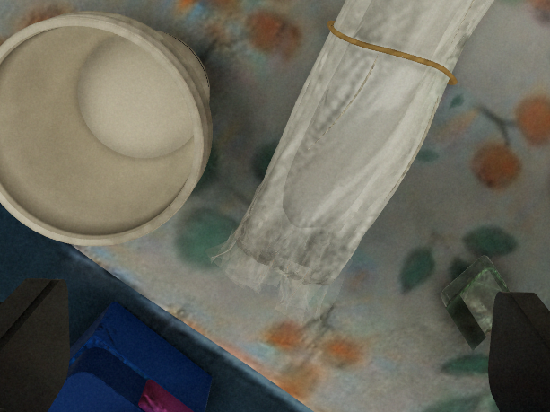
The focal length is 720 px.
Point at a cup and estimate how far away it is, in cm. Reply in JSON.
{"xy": [121, 118], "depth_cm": 31.0}
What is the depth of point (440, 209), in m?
0.34
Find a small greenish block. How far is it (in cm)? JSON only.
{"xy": [475, 293], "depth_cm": 33.2}
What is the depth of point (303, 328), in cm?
35.0
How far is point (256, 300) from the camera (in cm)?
34.7
